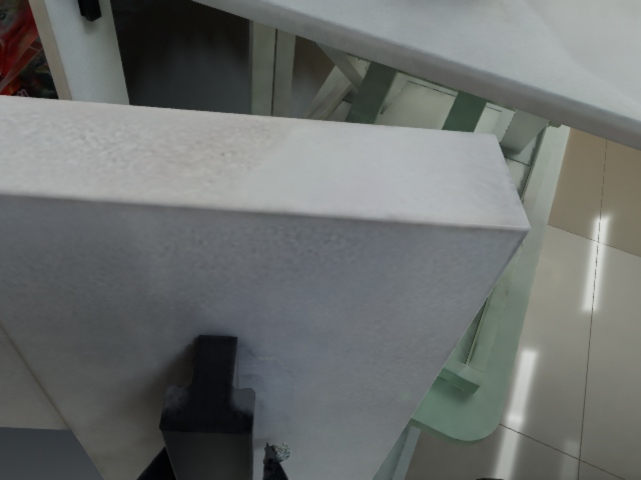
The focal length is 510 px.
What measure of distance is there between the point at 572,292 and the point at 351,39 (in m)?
1.100

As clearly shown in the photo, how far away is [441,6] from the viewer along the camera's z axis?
357 mm

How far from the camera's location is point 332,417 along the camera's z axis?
0.100 meters

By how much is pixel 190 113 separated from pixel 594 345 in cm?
126.1

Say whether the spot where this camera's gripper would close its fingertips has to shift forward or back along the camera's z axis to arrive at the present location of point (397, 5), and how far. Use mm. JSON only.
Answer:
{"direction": "forward", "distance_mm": 250}

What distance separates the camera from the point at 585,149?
1623mm

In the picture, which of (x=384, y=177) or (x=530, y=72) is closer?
(x=384, y=177)

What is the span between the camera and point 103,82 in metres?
0.480

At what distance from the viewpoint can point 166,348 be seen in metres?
0.079

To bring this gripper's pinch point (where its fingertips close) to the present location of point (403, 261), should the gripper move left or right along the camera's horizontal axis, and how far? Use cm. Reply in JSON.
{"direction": "right", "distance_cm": 3.0}

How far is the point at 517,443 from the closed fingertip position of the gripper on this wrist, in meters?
1.013

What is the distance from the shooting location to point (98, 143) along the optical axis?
60mm

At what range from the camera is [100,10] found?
42.3cm

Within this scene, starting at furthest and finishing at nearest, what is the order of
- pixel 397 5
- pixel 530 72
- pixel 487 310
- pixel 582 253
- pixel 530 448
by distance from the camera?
pixel 582 253
pixel 530 448
pixel 487 310
pixel 397 5
pixel 530 72

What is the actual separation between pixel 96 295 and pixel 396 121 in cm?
91.7

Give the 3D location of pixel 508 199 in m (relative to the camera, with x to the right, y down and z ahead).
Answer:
(0.022, -0.005, 0.062)

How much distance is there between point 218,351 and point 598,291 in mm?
1353

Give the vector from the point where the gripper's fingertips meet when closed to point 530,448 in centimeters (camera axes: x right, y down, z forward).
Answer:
(40.9, 34.4, 87.0)

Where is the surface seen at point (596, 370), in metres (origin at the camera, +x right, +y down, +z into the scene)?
(0.576, 0.273, 1.100)

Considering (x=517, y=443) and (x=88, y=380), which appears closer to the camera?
(x=88, y=380)

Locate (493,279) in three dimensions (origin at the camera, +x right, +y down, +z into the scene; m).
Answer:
(0.022, 0.005, 0.067)

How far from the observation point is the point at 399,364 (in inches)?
3.30

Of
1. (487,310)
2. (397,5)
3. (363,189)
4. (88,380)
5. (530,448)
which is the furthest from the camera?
(530,448)

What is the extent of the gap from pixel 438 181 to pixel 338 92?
3.025ft

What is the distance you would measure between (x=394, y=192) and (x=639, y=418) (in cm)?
121.1

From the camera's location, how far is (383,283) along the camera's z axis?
0.067 metres

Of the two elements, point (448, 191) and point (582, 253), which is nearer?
point (448, 191)
